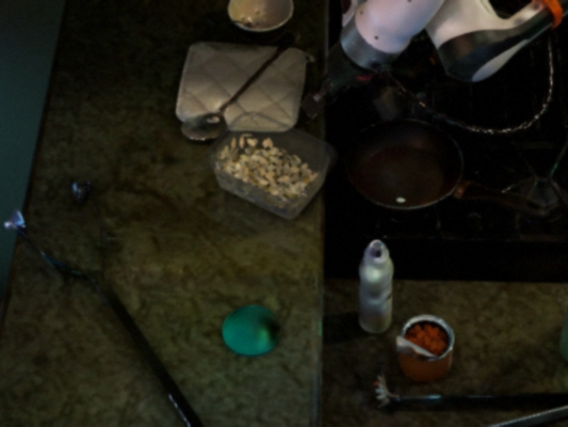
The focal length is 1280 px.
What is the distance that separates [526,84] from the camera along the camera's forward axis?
2.395 metres

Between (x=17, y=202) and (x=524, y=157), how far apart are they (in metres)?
1.252

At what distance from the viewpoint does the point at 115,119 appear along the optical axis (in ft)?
7.049

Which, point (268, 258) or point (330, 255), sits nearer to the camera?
point (268, 258)

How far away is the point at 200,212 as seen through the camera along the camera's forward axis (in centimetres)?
201.3

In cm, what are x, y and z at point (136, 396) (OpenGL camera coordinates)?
(-20.8, -25.9, -180.7)

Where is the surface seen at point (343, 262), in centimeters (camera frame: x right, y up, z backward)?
(10.0, -8.2, -214.7)

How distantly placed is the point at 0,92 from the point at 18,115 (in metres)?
0.075

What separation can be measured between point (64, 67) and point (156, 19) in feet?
0.632

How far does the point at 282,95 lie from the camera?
2150mm

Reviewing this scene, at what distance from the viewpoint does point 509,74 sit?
241.4 cm

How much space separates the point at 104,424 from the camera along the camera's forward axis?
1.781 metres

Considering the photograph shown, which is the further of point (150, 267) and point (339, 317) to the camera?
point (339, 317)

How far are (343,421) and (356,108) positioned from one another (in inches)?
25.90

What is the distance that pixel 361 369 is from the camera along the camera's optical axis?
2.020 metres

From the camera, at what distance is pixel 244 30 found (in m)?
2.185

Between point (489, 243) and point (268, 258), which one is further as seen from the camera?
point (489, 243)
